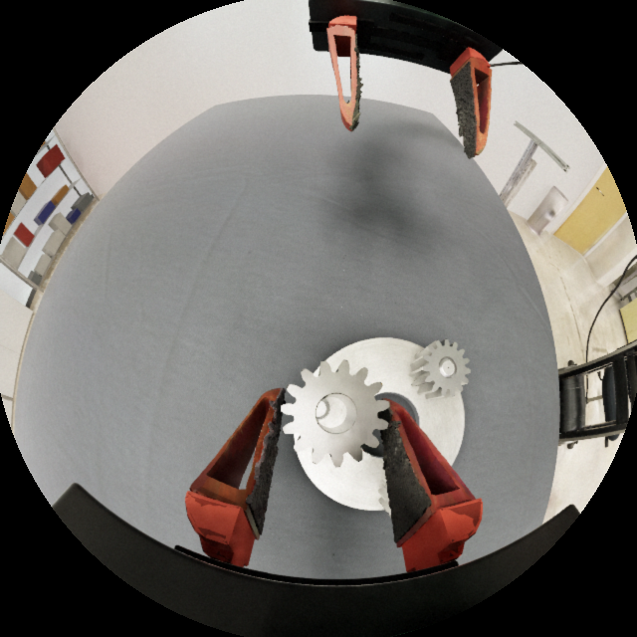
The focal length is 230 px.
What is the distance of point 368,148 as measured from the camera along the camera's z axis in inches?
12.60

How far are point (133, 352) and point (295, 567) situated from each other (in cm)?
24.8

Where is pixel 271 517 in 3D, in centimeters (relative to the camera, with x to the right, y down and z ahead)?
(-3.6, 15.2, 12.2)

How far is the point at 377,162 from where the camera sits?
0.297 m

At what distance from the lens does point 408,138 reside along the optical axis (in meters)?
0.360

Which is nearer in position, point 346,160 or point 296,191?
point 296,191

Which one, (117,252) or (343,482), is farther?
(117,252)

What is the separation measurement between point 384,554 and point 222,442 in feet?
0.546

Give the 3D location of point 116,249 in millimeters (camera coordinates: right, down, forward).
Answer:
(-304, -104, 232)

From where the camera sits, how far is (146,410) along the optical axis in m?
0.151

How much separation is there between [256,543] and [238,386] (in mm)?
138

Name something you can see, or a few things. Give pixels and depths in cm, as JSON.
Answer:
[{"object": "silver gear", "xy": [426, 367], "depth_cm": 13.7}]

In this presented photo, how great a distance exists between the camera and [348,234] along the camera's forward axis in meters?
0.226

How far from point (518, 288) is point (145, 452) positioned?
445mm

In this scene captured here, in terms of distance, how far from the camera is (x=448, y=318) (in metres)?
0.188

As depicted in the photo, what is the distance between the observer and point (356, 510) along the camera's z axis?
126 mm

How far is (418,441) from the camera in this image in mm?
67

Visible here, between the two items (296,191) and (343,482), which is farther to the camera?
(296,191)
